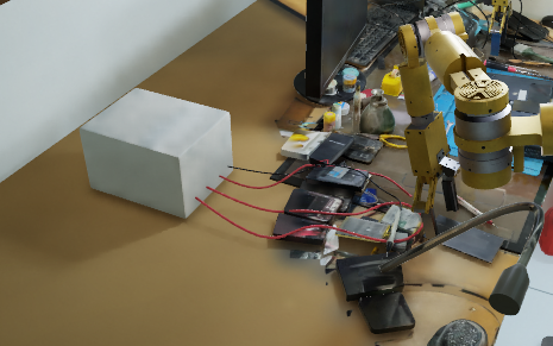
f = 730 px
Behind the white power supply located at <142, 140>, at a greater camera distance, sits the monitor located at <334, 32>, by 0.28 m.
The estimated depth of the spot at <137, 239> from the camera is 1.42 m.
Between the spot at <378, 39> and the dark green bottle located at <382, 118>, the greater distance from the camera belongs to the spot at <378, 39>.
Of the spot at <52, 302> and the spot at <509, 51>, the camera is farther from the spot at <509, 51>.
The distance between the lens and the spot at <0, 201> is 1.53 m.
distance from the white power supply located at <142, 140> to the monitor located at <334, 32> is roughly 0.56 m
